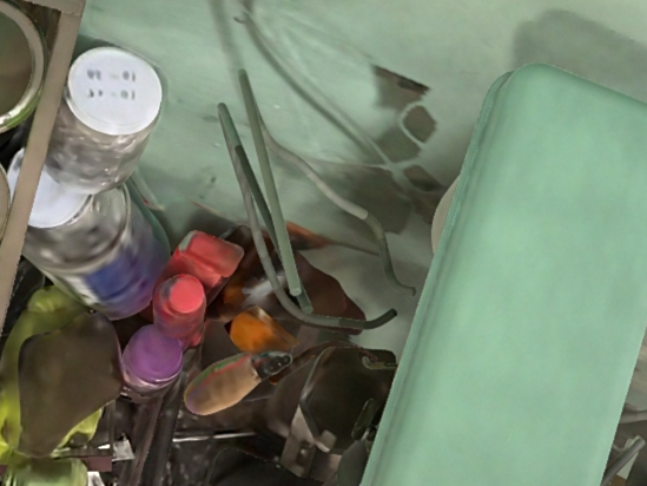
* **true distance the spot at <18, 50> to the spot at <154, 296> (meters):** 0.35
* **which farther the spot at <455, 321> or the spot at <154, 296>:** spot at <154, 296>
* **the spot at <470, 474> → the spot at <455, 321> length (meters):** 0.12
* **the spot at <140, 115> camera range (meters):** 2.94
